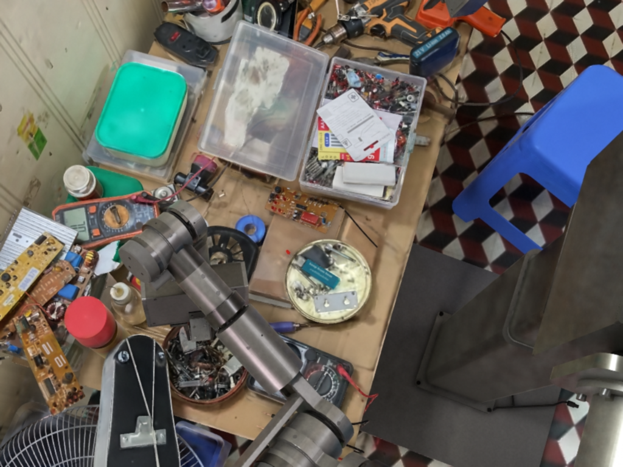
Question: Now determine: the fan seen at (134,372) or the blue plastic stool, which is farther from the camera?
Answer: the blue plastic stool

Question: Of the circuit board seen at (53,362) and the brown circuit board seen at (297,206), which sits deeper in the scene?
Answer: the brown circuit board

Question: How far is the brown circuit board seen at (297,206) away from the round tray seen at (359,280)? Give it in m.
Answer: 0.17 meters

